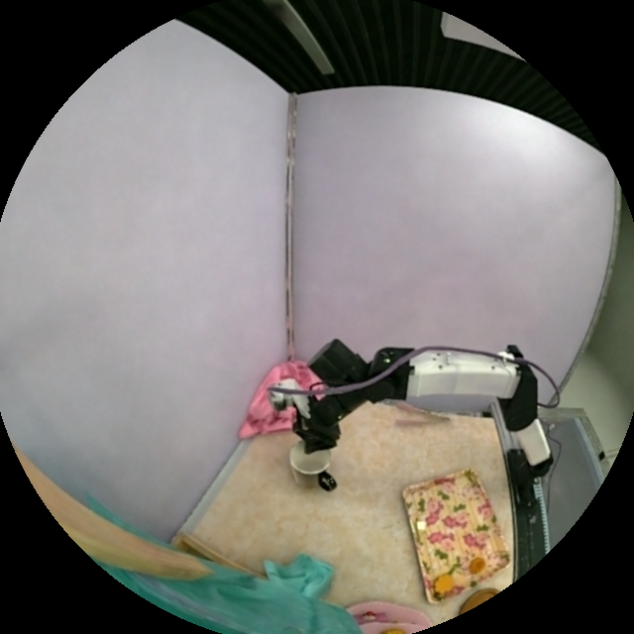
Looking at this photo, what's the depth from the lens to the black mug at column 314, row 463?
about 46.8 centimetres
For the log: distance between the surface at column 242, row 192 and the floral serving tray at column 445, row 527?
about 84.0 centimetres
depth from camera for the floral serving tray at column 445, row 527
about 28.4 centimetres
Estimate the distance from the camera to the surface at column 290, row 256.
about 63.4 centimetres
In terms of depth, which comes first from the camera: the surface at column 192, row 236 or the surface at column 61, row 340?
the surface at column 61, row 340
